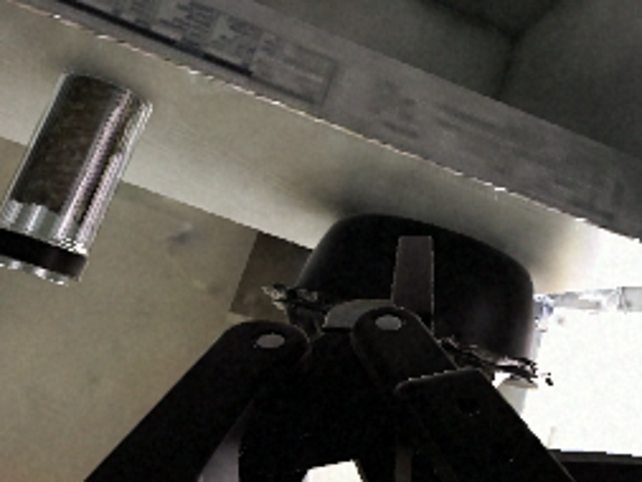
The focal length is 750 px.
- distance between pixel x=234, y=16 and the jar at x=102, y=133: 8.4cm
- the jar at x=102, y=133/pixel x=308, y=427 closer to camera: pixel x=308, y=427
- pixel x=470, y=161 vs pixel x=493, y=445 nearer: pixel x=493, y=445
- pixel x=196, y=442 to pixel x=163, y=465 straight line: 0.5cm
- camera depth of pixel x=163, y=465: 9.2cm
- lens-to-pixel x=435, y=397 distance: 9.5cm
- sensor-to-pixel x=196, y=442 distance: 9.6cm
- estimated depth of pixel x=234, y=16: 30.1cm
